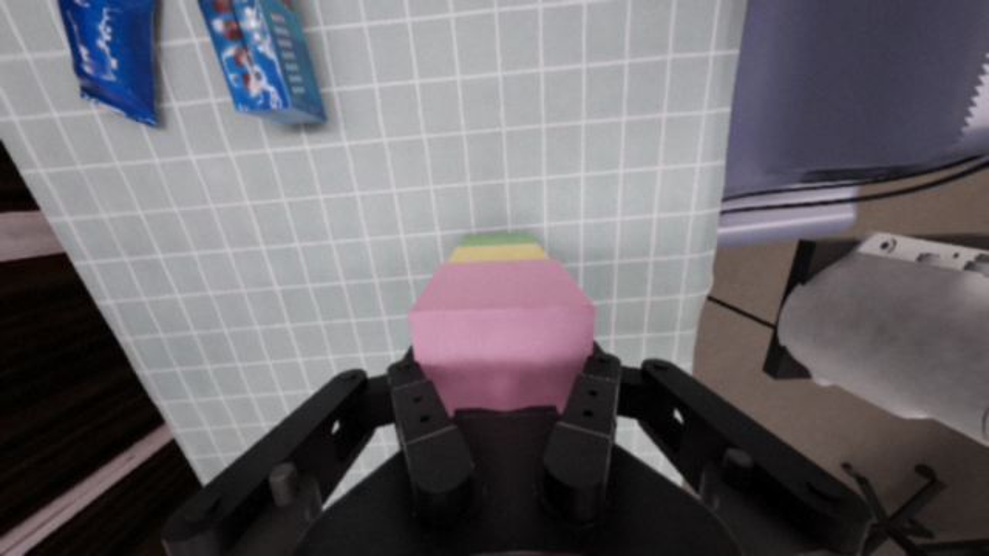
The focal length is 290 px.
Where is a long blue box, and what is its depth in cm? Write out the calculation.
Location: (266, 91)
Opposite edges: (222, 72), (307, 48)
Size in the image = sqrt((307 - 222)**2 + (72 - 48)**2) = 88 px
Actual size ~ 7.1 cm
Distance from the camera = focal length * actual size / size in the image = 290 * 7.1 / 88 = 23.4 cm
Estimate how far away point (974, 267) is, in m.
0.250
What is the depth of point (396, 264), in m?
0.326
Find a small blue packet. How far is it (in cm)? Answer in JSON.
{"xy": [90, 31], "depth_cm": 23.5}
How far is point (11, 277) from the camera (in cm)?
39.0
